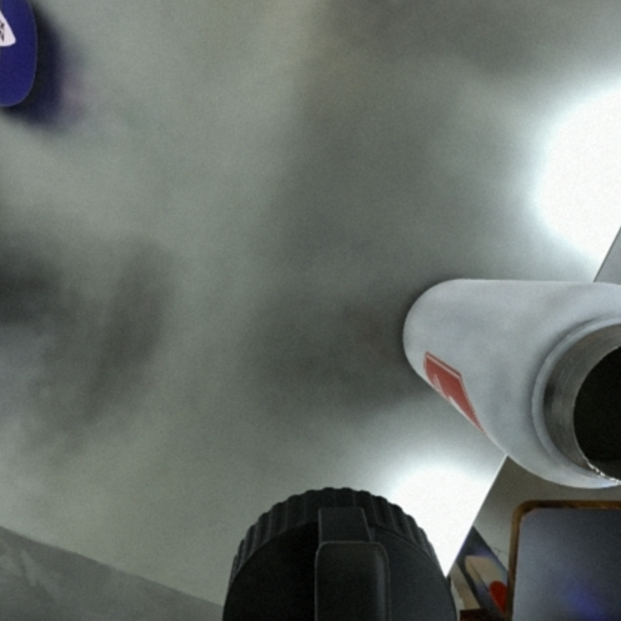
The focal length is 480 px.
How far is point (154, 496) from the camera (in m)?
0.43
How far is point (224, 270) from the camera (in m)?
0.39
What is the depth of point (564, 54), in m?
0.36
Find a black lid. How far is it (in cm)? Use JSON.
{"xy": [366, 562], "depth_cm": 9.5}
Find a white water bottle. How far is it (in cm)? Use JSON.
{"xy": [580, 409], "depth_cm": 27.1}
